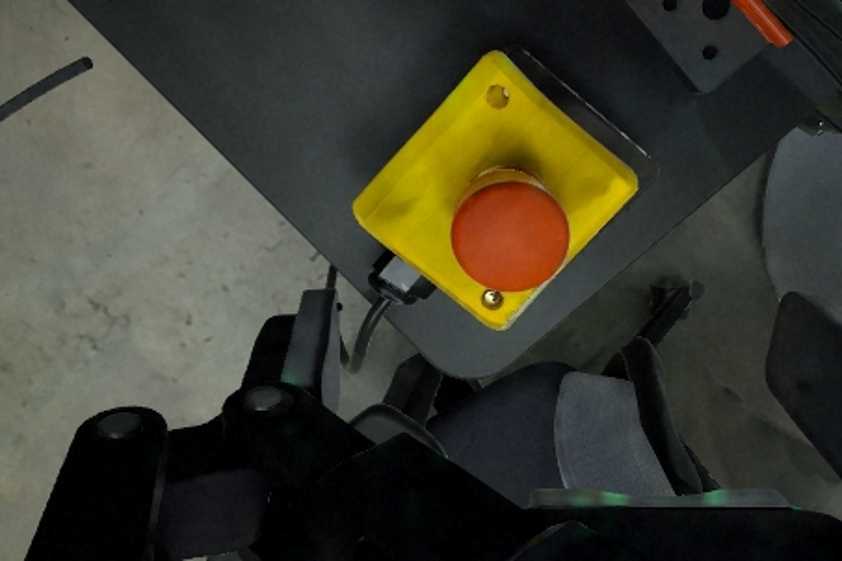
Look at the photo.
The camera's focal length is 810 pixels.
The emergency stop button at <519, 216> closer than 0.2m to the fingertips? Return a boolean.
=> True
